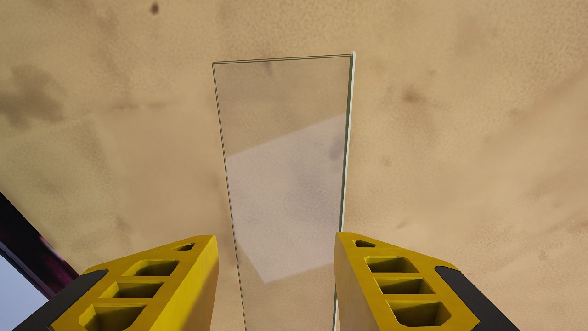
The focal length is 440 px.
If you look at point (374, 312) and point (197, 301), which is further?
point (197, 301)

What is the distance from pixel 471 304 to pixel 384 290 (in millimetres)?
20

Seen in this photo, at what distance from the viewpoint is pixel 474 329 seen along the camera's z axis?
7.9cm

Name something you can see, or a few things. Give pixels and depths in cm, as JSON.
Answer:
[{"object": "clear glass strip", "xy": [308, 141], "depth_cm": 19.1}]

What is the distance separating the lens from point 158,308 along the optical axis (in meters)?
0.09

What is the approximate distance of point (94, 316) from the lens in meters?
0.09

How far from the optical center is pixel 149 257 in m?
0.11

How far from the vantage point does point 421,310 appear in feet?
0.30

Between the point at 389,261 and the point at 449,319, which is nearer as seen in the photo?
the point at 449,319

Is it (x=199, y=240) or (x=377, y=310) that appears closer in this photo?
(x=377, y=310)

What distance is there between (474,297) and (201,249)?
68mm

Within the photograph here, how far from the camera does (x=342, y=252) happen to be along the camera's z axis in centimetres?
12.1

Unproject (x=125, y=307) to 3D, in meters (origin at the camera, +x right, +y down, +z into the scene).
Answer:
(-0.034, 0.029, 0.089)

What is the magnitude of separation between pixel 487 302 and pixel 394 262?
28mm

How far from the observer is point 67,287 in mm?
97

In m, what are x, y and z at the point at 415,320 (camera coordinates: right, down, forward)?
(0.026, 0.032, 0.092)

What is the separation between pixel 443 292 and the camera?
0.09 m

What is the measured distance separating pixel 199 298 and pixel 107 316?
0.03 metres
